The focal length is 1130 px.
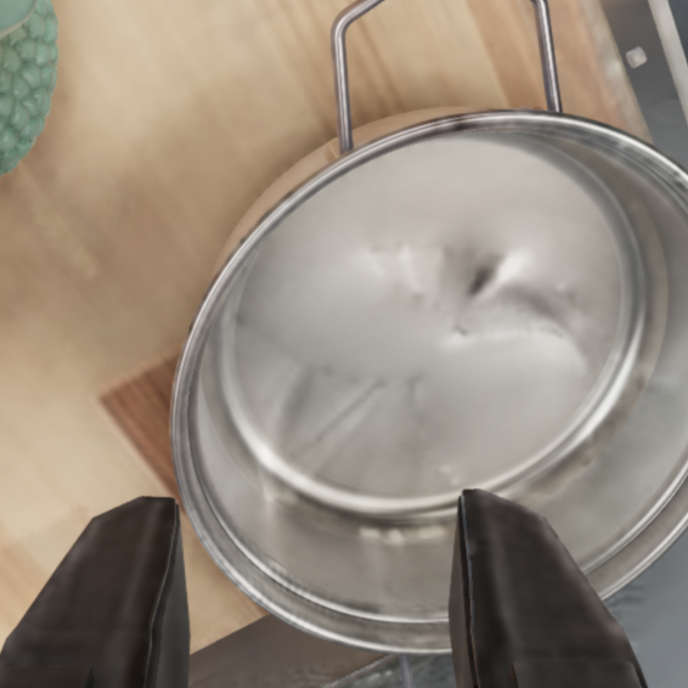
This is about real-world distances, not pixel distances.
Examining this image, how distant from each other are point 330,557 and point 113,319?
62 millimetres

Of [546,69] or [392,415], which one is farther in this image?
[392,415]

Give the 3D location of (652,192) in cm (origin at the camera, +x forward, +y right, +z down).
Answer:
(18.9, 5.1, -2.5)

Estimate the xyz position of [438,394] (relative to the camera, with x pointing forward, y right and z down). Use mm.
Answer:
(222, 19, 10)

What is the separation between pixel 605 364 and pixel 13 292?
114 millimetres

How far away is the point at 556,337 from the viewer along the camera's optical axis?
22.0 cm

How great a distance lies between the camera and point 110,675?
12.3 cm

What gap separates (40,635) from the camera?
0.419 feet

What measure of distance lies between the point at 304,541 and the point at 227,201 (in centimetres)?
6.7

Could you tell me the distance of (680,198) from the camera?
0.181m

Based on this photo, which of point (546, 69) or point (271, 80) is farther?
point (271, 80)

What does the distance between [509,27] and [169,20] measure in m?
0.056

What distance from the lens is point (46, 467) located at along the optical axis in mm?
216

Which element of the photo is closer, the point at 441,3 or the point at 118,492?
the point at 441,3

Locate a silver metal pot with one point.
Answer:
(384, 379)

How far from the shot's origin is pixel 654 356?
0.221 meters

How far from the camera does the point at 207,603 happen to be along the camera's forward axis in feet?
0.785

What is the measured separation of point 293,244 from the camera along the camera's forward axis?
20.1cm
